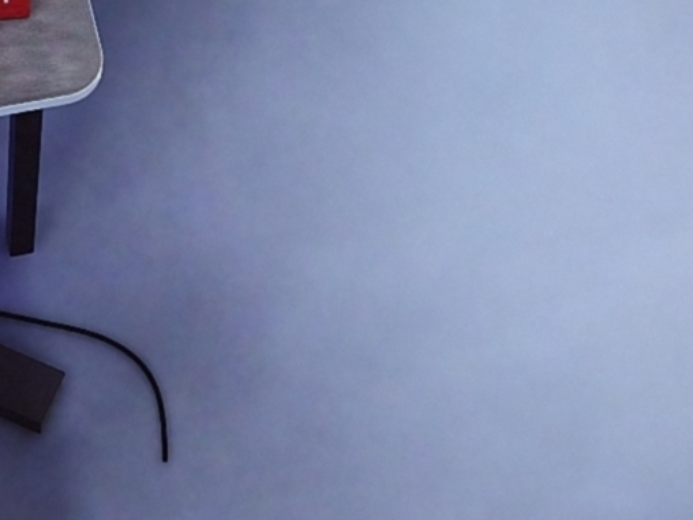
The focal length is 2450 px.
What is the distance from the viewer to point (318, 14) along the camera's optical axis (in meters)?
4.261

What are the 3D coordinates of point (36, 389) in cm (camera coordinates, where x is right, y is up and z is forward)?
(-49.2, -20.6, 387.8)

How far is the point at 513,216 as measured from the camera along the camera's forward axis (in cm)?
417.1

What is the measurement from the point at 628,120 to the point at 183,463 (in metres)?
1.000

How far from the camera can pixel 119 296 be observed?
4.017 m

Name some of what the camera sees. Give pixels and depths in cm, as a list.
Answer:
- charger [27,395]: 387.3 cm

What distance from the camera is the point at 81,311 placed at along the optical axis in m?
3.998

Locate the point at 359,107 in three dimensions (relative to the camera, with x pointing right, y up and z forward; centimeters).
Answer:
(2.2, 26.2, 420.6)

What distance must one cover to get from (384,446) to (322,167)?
0.500 meters

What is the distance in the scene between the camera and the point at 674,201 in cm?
422.4

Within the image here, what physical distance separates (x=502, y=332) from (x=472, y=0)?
0.619m

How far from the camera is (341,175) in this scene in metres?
4.154

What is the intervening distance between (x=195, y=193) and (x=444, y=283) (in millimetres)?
442

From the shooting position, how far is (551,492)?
399.9cm

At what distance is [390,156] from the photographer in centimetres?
418.0
